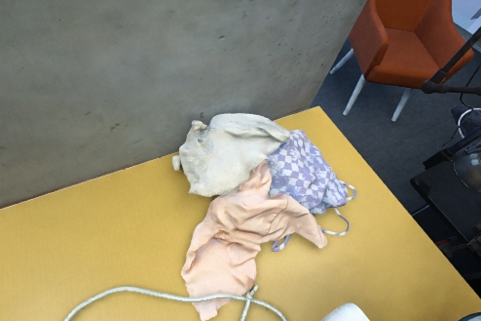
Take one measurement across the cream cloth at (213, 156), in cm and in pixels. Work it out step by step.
True span ≈ 19.1 cm
Endpoints: (188, 180), (258, 115)
Apparent span = √((258 - 188)² + (180 - 115)²) = 96 px
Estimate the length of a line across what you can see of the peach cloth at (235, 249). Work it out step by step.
True span ≈ 23.4 cm
Endpoints: (187, 288), (296, 201)
Apparent span = √((296 - 187)² + (288 - 201)²) = 139 px
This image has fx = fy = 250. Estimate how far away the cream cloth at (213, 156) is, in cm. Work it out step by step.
Depth = focal length · true span / apparent span = 250 · 19.1 / 96 = 49.7 cm
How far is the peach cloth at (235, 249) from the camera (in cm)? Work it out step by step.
Depth = focal length · true span / apparent span = 250 · 23.4 / 139 = 42.1 cm
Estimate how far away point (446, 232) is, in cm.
120.1
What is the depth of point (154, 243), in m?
0.444
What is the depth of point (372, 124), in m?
1.750
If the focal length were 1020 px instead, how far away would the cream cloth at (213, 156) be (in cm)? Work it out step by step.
Depth = focal length · true span / apparent span = 1020 · 19.1 / 96 = 202.9 cm
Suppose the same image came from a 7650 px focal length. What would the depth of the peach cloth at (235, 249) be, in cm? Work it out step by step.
Depth = focal length · true span / apparent span = 7650 · 23.4 / 139 = 1287.8 cm
